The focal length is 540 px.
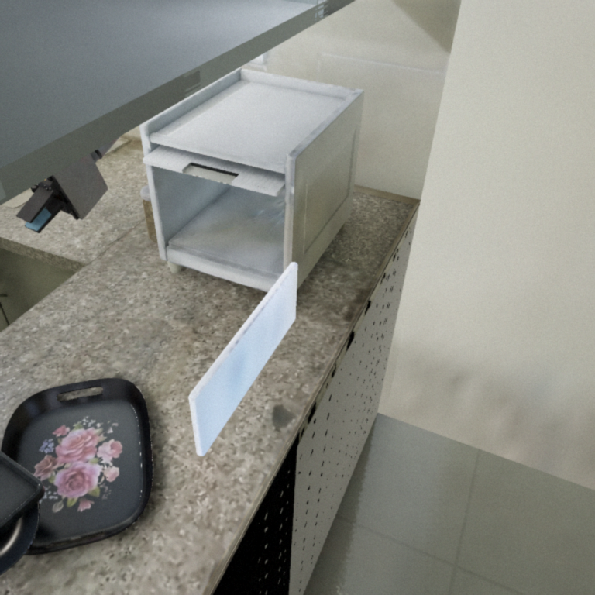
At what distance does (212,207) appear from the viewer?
1.220 metres

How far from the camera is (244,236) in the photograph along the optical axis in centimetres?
113.3

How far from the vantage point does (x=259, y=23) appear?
15.91 inches

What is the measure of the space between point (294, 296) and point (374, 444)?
4.528ft

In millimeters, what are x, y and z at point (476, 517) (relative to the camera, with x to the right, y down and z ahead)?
(557, 685, 1686)

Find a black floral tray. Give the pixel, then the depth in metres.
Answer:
[69, 457], 0.809 metres

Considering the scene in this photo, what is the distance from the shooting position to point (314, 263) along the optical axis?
3.696 feet

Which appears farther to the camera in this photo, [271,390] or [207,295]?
[207,295]

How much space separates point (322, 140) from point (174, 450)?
0.575 meters

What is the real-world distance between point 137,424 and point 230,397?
395 mm

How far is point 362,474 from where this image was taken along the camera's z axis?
1789 millimetres

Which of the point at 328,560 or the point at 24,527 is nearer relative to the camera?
the point at 24,527

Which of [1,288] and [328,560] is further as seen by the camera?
[328,560]

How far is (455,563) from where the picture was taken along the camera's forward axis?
157.6 centimetres

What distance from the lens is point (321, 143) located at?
954 mm

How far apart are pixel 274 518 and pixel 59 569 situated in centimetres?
32.6

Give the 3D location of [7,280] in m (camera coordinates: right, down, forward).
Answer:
(-0.762, -0.044, 1.425)

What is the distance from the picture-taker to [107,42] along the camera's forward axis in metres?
0.353
